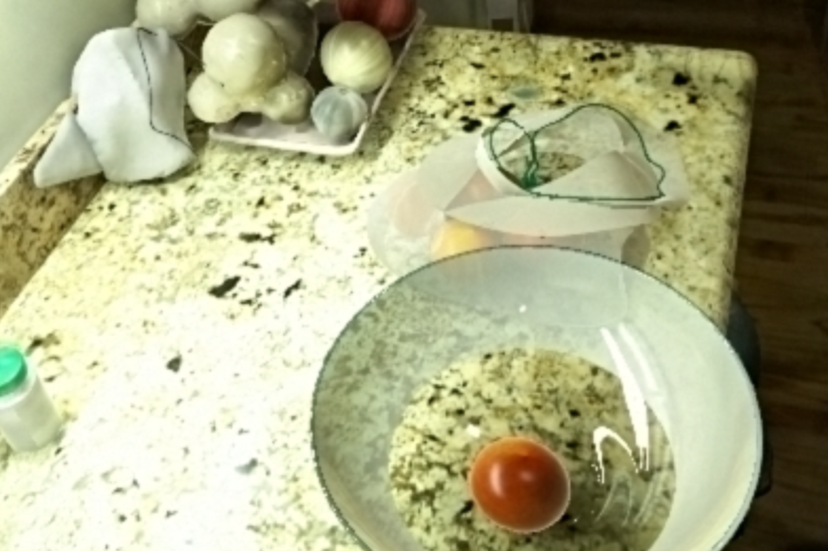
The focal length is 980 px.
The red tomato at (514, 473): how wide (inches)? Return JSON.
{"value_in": 2.6}
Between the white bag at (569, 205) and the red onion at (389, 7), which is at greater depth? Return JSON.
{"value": "red onion"}
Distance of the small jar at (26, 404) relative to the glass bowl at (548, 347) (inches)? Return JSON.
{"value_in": 16.4}
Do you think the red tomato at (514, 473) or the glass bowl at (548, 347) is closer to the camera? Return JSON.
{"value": "red tomato"}
